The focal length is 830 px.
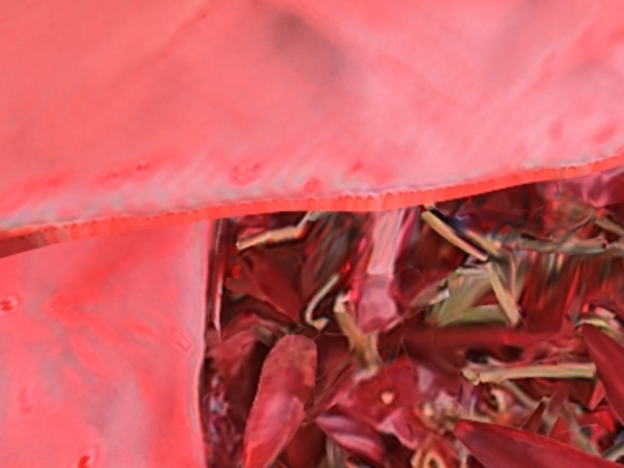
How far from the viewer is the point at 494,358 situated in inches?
11.86

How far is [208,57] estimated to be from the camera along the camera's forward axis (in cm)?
17.7

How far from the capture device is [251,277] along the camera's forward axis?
1.014 feet

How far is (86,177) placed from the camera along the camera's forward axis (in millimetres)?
158

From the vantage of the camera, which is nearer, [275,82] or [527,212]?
[275,82]

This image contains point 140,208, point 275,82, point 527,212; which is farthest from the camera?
point 527,212

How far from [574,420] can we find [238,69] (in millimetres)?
203

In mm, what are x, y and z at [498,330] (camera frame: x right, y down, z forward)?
(67, 35, 301)

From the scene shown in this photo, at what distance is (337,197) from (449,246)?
0.17m

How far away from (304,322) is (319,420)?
0.135 feet

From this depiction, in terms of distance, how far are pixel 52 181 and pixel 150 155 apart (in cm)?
1.9

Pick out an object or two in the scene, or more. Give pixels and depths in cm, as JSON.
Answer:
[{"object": "pinkish red chili", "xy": [262, 449], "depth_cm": 28.3}]

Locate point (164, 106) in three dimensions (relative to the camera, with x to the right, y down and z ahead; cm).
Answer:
(-3.1, -2.7, 17.2)

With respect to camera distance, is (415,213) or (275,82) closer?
(275,82)

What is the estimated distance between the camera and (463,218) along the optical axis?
35.5cm

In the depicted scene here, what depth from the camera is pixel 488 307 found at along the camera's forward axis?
1.004 feet

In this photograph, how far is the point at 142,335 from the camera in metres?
0.29

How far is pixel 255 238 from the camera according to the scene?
30.2cm
